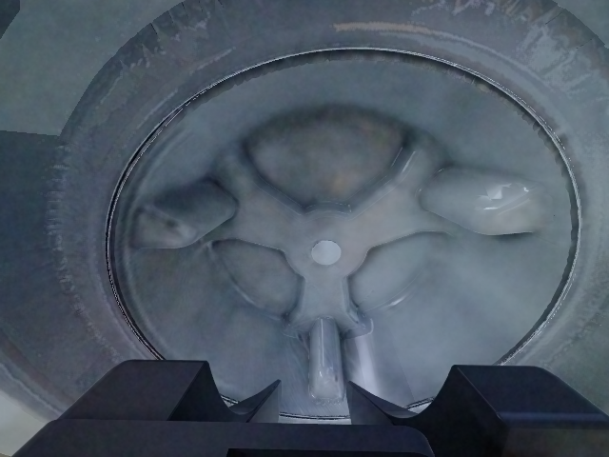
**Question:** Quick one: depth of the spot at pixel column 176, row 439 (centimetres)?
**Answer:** 2.8 cm

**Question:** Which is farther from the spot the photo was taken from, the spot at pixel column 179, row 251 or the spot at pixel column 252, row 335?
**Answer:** The spot at pixel column 252, row 335

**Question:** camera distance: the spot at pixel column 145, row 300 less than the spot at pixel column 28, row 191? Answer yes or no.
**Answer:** No

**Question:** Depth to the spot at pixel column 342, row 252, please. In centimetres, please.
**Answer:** 17.4 cm

